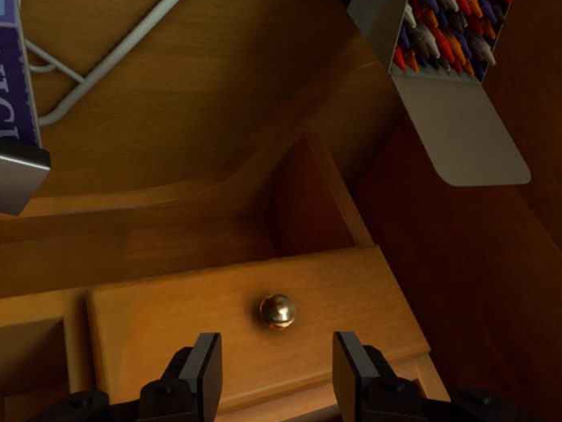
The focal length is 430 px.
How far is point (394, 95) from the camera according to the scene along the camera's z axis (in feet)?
1.318

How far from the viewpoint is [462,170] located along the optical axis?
0.714 ft

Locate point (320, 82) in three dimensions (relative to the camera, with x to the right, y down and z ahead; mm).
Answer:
(33, -108, 370)

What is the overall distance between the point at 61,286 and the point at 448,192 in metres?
0.360

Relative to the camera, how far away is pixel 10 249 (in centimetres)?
38.8

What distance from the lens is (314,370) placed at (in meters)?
0.247

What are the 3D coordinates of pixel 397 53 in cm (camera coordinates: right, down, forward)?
(6.1, -8.2, 23.2)

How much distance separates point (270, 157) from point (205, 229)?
114 millimetres

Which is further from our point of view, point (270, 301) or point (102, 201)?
point (102, 201)

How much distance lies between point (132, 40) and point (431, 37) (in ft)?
0.603

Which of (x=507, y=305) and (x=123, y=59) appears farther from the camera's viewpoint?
(x=507, y=305)

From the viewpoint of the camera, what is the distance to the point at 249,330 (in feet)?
0.820

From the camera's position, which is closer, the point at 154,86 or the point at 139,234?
the point at 154,86

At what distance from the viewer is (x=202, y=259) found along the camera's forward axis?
444 mm

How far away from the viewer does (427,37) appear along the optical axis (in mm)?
236

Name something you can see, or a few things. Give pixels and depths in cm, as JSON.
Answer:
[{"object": "white coat hanger", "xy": [111, 61], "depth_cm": 29.1}]

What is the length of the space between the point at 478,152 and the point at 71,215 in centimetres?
33.6

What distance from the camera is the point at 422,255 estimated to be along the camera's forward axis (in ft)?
1.405
